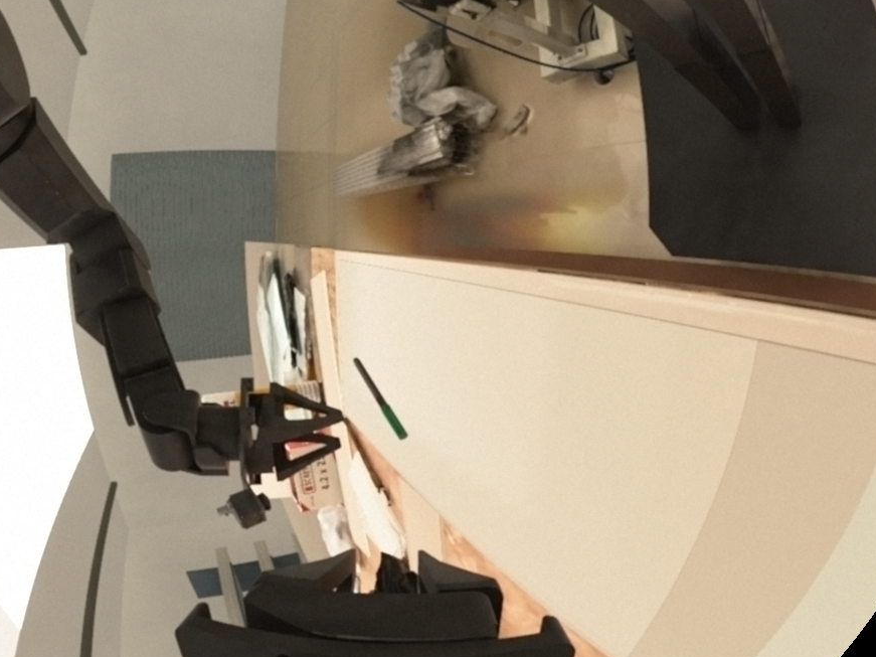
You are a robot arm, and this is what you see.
In the gripper frame, the vertical correction needed to align with the large flat beige sheet located at (580, 466) is 3.2 centimeters up.
Lining my fingers up with the large flat beige sheet located at (580, 466) takes a sideways move of 11.1 centimeters right.
Distance from the fingertips to the spot at (242, 524): 17.7 centimeters.
The lateral offset of the spot at (256, 445) from the gripper fingertips is 12.9 centimeters left.
Along the gripper's pointing direction, the large flat beige sheet located at (580, 466) lies ahead of the fingertips by 3.6 centimeters.
From the fingertips, the distance to the spot at (506, 618) comes to 22.6 centimeters.
